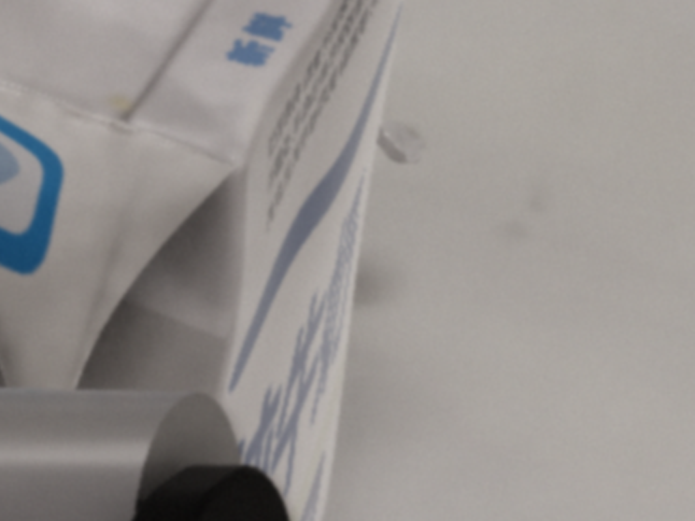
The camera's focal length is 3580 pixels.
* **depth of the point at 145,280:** 29 centimetres.
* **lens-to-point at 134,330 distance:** 30 centimetres.
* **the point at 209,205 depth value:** 29 centimetres.
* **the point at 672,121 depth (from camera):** 46 centimetres.
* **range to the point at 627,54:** 47 centimetres.
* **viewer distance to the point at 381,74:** 34 centimetres.
